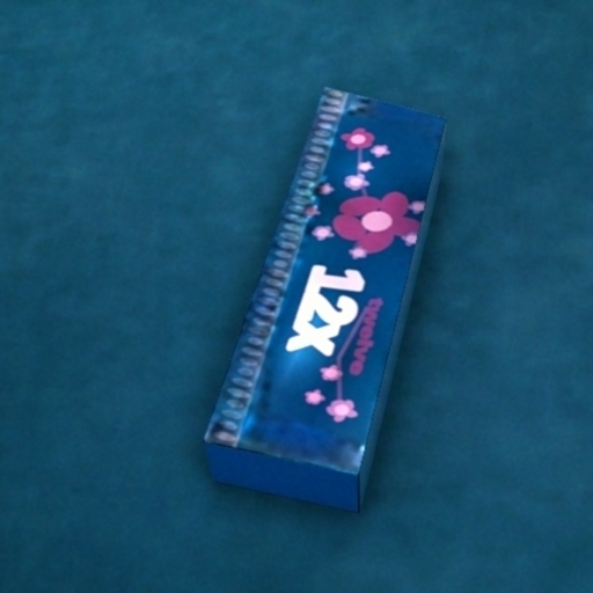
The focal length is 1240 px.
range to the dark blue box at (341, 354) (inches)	17
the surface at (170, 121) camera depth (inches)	21
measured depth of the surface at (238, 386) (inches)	17
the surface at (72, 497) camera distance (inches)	18
